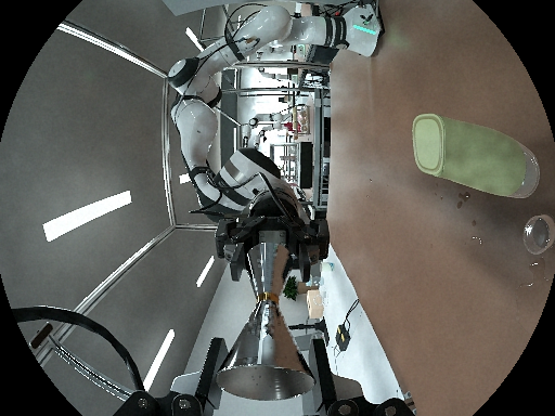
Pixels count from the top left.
Query: Which gripper-frame move puts the fingers right at the green bottle at pixel column 447, row 140? Round it. Write numbers in words.
Result: Right by thirteen centimetres; up by twelve centimetres; forward by four centimetres.
